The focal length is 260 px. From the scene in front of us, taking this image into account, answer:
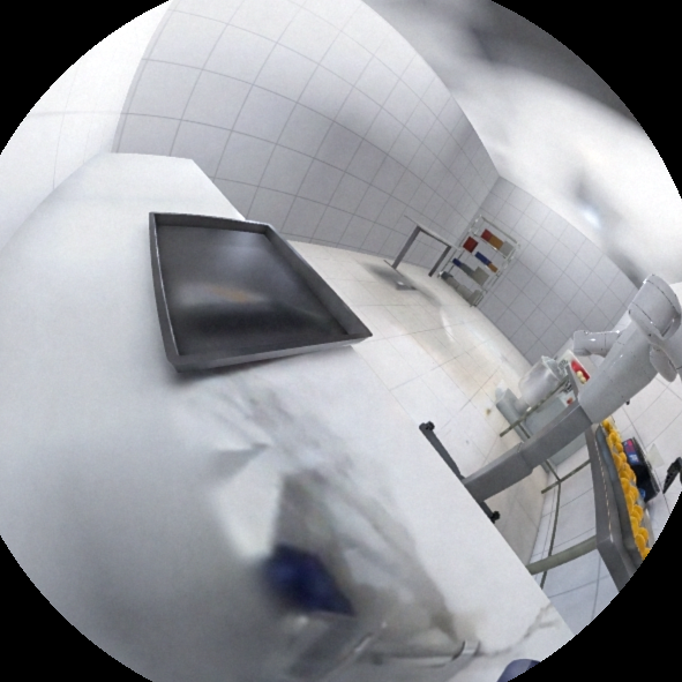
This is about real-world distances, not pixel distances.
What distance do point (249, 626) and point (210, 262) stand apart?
1.710 feet

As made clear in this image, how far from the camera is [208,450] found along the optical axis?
0.684 ft

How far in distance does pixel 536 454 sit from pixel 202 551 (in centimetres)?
105.5

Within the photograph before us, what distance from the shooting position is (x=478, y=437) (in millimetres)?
1828

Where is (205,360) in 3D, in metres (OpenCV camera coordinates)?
(-0.141, 0.020, 0.248)

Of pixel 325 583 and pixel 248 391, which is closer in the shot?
pixel 325 583

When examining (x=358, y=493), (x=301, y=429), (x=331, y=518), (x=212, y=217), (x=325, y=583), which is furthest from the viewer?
(x=212, y=217)

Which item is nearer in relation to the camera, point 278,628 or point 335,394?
point 278,628

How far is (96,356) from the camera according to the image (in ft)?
0.655

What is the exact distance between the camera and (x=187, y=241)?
0.449 metres

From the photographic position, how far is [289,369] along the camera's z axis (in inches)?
13.35

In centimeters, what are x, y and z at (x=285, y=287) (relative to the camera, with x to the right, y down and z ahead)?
(-10.5, -10.2, 48.7)

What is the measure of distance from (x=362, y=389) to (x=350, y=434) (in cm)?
8.8

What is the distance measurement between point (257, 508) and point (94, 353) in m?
0.243

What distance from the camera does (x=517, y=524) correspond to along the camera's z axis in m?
1.281

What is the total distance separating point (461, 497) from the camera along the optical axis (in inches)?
11.86

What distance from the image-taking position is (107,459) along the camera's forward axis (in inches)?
5.71
